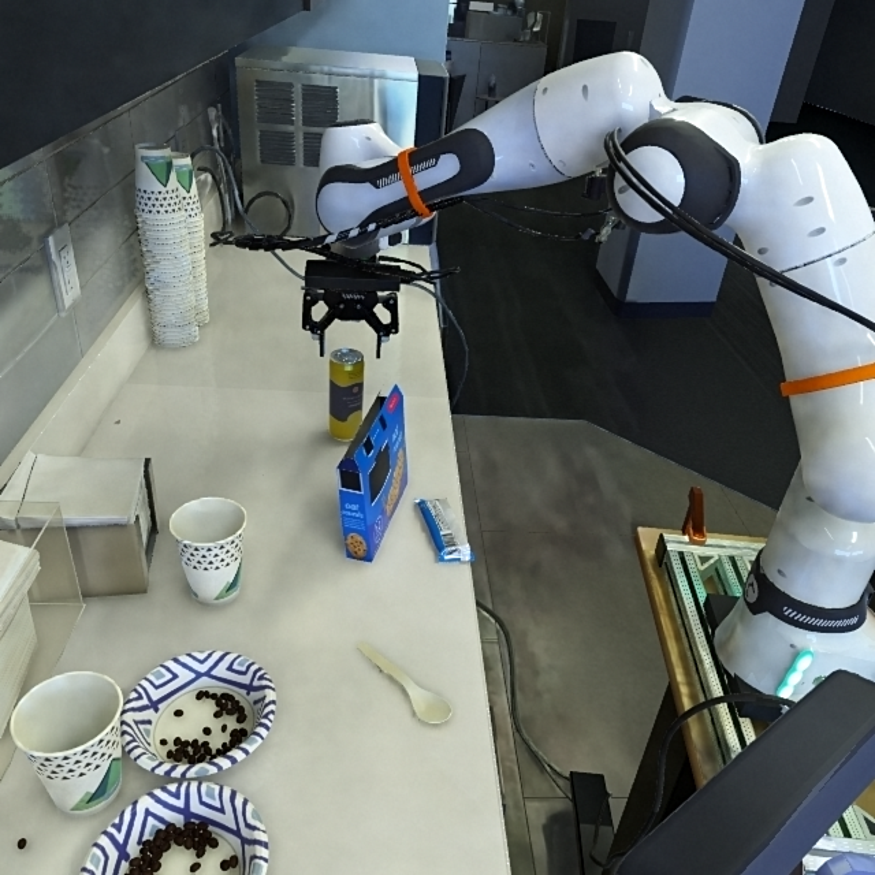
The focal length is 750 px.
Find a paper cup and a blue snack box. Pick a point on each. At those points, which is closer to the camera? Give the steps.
Paper cup: pixel (218, 550), depth ≈ 85.5 cm
Blue snack box: pixel (368, 514), depth ≈ 97.0 cm
Comparison: 85.5 < 97.0
Closer to the camera: paper cup
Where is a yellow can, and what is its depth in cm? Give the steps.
Pixel: (339, 408)
Edges: (344, 440), (347, 348)
Apparent size = sqrt((347 - 344)^2 + (440 - 348)^2) = 92 px
Real size ≈ 15.0 cm
Distance from the camera = focal length * real size / apparent size = 750 * 15.0 / 92 = 122.3 cm
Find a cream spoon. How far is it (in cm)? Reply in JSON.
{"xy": [440, 708], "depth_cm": 81.1}
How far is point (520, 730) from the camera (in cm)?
179.7
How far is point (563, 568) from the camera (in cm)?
232.2
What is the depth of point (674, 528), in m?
2.538
